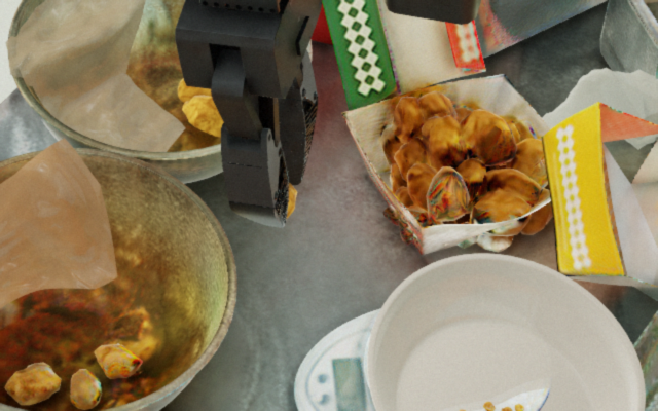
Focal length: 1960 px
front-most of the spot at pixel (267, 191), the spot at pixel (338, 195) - the spot at pixel (267, 191)
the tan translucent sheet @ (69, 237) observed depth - 116 cm
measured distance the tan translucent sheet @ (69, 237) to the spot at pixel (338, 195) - 21 cm
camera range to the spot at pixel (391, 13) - 127 cm
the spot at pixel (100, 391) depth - 117 cm
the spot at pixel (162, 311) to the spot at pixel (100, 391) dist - 7 cm
